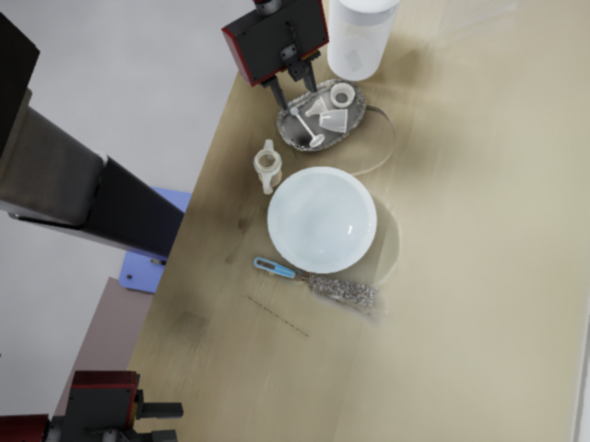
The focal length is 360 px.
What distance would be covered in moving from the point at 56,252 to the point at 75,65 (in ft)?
2.858

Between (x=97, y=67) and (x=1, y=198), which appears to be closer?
(x=1, y=198)

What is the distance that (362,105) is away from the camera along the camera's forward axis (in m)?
0.771

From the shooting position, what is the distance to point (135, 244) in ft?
2.993

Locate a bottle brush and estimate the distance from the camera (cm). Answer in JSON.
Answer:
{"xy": [281, 272], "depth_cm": 70.2}

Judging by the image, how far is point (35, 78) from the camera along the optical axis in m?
1.666

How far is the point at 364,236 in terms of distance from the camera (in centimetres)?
67.9

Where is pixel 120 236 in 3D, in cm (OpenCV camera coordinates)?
(-40.0, 3.5, 82.9)

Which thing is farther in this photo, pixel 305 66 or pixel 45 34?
pixel 45 34

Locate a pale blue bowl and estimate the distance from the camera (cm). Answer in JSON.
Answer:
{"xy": [312, 236], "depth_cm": 72.1}

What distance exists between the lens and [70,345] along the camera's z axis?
1414mm

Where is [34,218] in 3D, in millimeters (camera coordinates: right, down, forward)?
(-511, -5, 710)

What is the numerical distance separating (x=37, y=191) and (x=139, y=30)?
1458 millimetres

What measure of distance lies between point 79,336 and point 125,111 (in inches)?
38.16

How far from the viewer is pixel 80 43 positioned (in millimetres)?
1702

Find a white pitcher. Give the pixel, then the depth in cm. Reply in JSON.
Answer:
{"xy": [371, 31], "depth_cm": 64.5}

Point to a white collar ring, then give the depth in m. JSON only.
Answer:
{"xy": [348, 92], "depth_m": 0.789}

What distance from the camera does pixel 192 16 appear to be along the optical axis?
67.84 inches

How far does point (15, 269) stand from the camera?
1482 mm

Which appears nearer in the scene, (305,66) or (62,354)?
(305,66)

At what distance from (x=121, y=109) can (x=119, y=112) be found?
19mm

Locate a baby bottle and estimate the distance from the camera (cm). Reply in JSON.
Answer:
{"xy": [266, 173], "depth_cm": 67.0}

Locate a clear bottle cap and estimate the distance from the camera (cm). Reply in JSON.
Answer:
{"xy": [329, 121], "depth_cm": 73.9}
